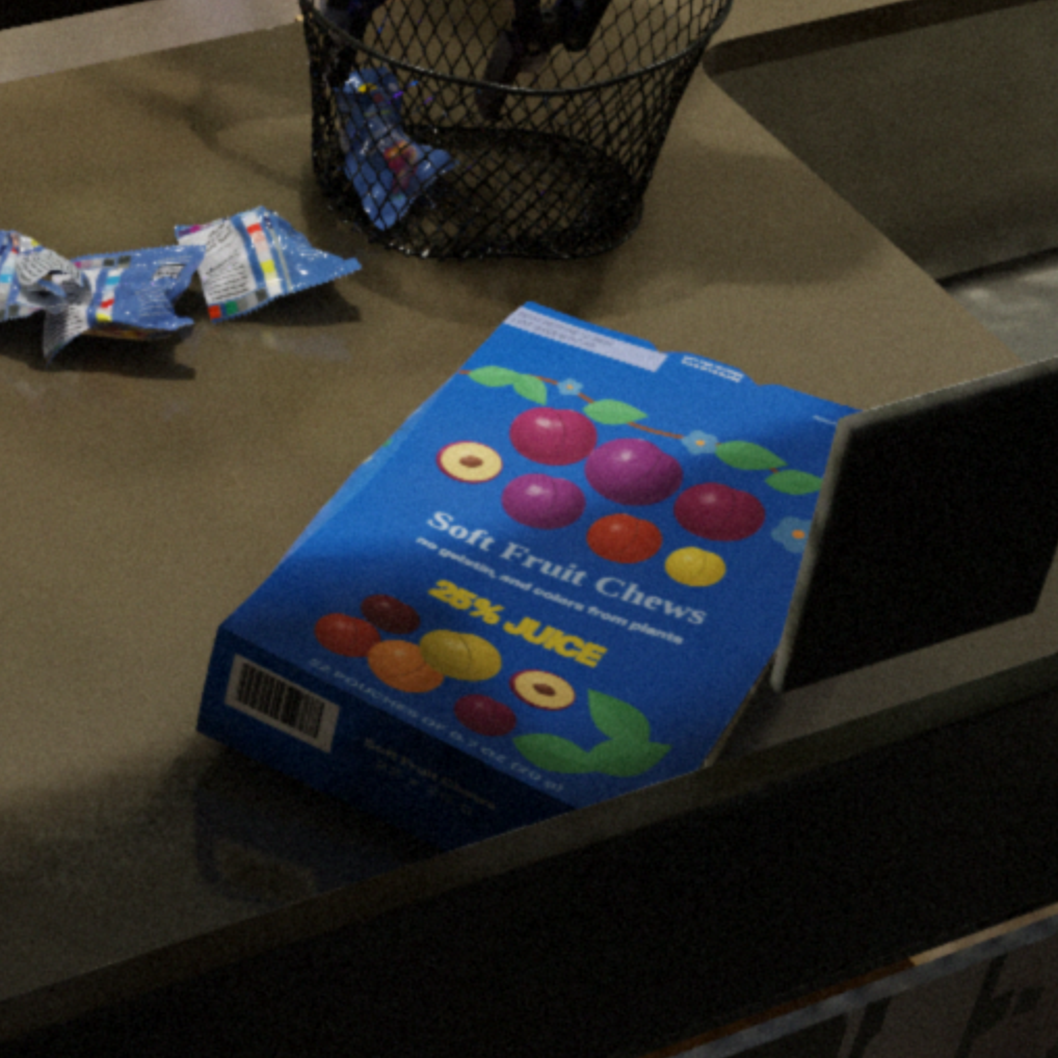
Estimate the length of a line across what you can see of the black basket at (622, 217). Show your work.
Physical size ≈ 17.8 cm
Edge pixels: (312, 140), (697, 63)
Apparent size = √((697 − 312)² + (140 − 63)²) = 393 px
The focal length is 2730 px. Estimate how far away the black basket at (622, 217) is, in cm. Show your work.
Distance from the camera = focal length × physical size / apparent size = 2730 × 17.8 / 393 = 123.6 cm
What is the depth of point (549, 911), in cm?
84.3
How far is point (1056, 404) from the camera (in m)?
0.788
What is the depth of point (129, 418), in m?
1.144
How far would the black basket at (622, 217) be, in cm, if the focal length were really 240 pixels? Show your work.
Distance from the camera = focal length × physical size / apparent size = 240 × 17.8 / 393 = 10.9 cm
